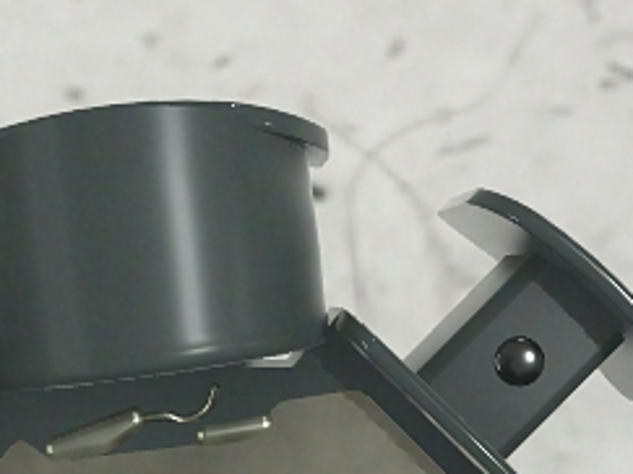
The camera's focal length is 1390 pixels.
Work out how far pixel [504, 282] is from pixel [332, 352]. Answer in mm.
about 13 millimetres
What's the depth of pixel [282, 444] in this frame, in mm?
about 102 millimetres
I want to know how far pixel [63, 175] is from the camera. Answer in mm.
about 90 millimetres
